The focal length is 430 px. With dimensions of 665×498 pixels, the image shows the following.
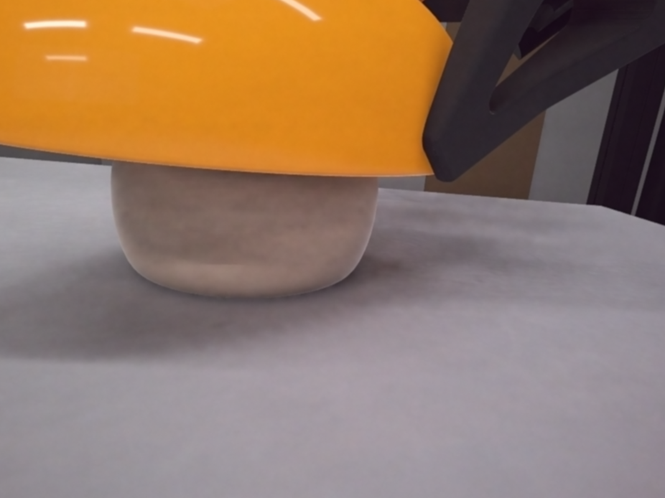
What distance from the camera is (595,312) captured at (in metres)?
0.10

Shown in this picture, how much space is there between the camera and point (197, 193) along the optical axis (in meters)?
0.08

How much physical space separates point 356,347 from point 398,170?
33mm

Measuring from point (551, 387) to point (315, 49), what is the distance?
0.06 meters

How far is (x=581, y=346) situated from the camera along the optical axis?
0.279 ft

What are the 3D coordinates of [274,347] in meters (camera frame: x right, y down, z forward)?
(-0.010, 0.017, 0.075)

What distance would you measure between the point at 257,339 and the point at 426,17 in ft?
0.23

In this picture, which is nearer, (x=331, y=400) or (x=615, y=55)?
(x=331, y=400)

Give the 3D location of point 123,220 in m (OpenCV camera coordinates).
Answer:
(-0.046, -0.006, 0.094)

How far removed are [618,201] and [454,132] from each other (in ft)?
4.31

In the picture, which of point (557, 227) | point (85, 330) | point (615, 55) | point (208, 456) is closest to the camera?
point (208, 456)

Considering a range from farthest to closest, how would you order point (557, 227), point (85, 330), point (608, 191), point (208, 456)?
point (608, 191) > point (557, 227) > point (85, 330) > point (208, 456)

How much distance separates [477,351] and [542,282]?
5.4cm

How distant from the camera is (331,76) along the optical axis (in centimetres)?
6.3

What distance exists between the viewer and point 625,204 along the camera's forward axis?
116.0 centimetres

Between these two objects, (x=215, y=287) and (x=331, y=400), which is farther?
(x=215, y=287)

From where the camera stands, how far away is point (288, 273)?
92 millimetres

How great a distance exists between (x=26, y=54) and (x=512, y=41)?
7.6 centimetres

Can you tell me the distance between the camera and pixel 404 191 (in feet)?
0.95

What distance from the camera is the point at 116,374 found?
0.06 metres

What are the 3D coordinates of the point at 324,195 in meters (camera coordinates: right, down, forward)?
(-0.002, -0.011, 0.090)

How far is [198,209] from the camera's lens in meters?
0.08

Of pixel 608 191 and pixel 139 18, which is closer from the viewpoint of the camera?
pixel 139 18
